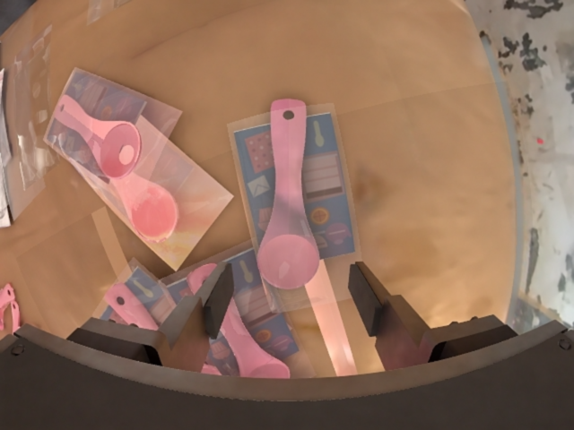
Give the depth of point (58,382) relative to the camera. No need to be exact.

Maybe 3 centimeters.

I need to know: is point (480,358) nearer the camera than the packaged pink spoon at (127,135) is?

Yes.

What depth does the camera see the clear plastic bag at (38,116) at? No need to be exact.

About 14 centimeters.

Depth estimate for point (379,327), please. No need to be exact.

Close to 9 centimeters.

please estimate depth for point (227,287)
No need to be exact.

It's about 11 centimeters away.

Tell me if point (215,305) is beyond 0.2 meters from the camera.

No.

